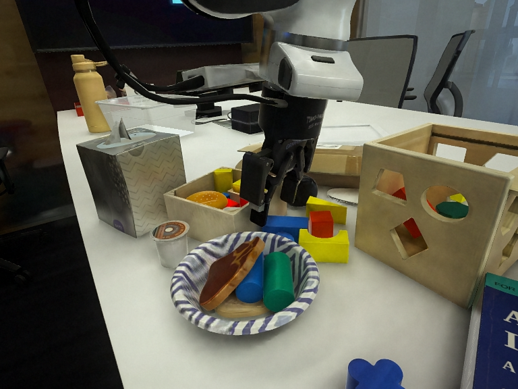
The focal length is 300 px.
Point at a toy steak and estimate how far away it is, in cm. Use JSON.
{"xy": [243, 258], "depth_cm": 31.0}
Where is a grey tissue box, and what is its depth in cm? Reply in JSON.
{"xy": [129, 195], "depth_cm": 42.2}
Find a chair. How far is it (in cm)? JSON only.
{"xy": [436, 106], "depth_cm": 175.5}
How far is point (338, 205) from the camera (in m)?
0.44
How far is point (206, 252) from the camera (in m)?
0.35
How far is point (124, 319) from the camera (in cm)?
31.3
